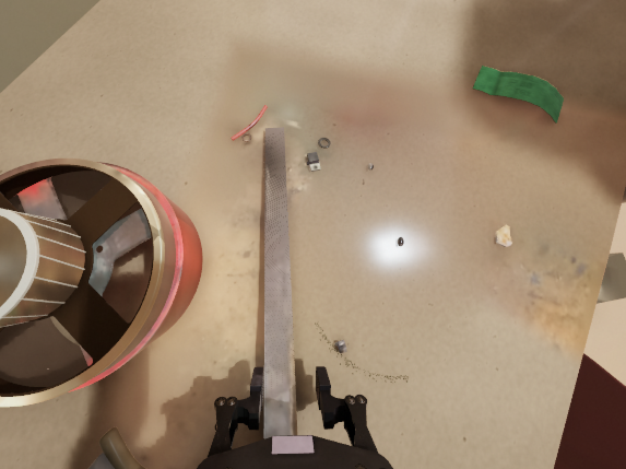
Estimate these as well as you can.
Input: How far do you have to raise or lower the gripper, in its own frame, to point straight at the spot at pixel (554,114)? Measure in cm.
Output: It's 22.0 centimetres up in the gripper's frame.
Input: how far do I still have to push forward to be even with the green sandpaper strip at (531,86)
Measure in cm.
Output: Roughly 10.3 centimetres.
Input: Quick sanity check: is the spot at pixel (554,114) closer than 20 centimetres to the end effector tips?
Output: nope
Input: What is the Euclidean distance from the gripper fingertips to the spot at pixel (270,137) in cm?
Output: Something like 21.2 centimetres.
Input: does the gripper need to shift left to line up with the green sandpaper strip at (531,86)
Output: nope
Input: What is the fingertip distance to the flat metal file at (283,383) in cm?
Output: Something like 1.3 centimetres.
